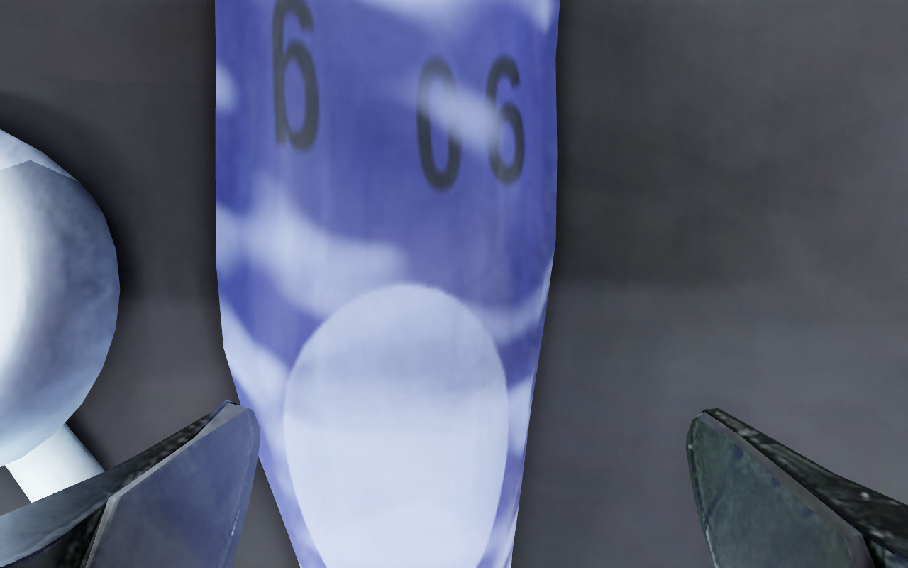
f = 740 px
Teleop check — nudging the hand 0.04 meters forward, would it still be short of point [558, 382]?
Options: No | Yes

No

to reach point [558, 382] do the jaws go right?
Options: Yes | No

Yes

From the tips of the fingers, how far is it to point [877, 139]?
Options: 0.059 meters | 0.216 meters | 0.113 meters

0.113 meters

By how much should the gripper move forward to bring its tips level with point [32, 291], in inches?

0.5 inches.

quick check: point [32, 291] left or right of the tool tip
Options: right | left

left

